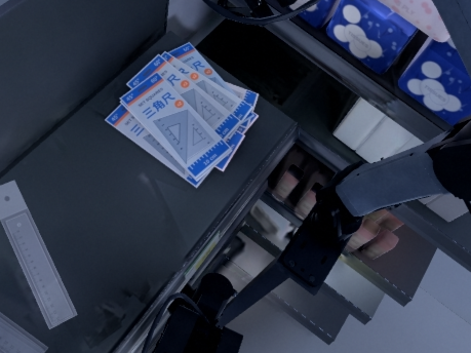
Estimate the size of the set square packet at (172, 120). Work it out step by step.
Actual size ≈ 19.1 cm
Opposite edges: (138, 84), (213, 164)
Apparent size = √((213 − 138)² + (164 − 84)²) = 110 px
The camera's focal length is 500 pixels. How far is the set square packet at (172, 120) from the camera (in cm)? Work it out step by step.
Distance from the camera = focal length × actual size ÷ apparent size = 500 × 19.1 ÷ 110 = 86.8 cm
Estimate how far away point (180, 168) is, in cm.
82.2
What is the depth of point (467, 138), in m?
0.471
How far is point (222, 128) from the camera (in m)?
0.857
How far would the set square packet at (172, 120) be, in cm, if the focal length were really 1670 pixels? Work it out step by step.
Distance from the camera = focal length × actual size ÷ apparent size = 1670 × 19.1 ÷ 110 = 290.0 cm
